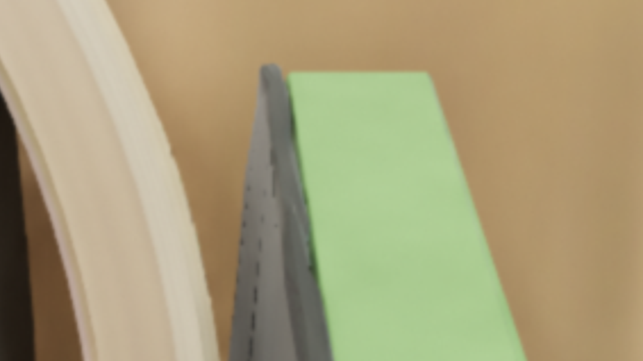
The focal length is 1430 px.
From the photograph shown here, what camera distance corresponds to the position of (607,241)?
116 mm

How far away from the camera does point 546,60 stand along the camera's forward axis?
0.115m

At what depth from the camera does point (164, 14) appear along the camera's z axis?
4.45 inches

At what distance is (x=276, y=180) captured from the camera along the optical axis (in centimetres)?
6.1

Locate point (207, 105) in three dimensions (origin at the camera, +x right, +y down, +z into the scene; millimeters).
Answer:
(-9, -6, 113)

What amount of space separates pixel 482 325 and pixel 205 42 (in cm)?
6.5

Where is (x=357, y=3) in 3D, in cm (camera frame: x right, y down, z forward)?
(0.3, -1.4, 11.4)

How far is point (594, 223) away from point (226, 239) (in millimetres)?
29

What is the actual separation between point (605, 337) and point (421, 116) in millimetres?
55

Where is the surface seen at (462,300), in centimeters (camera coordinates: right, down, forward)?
(0.5, 0.4, 5.3)

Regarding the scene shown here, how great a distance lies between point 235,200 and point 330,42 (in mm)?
15

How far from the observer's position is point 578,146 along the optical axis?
0.116m

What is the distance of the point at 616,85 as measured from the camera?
116 millimetres

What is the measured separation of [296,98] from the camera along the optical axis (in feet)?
0.221

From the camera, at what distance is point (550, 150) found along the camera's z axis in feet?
0.379

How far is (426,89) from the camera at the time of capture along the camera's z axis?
6.9 cm

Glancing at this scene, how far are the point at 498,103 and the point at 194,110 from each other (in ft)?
0.079
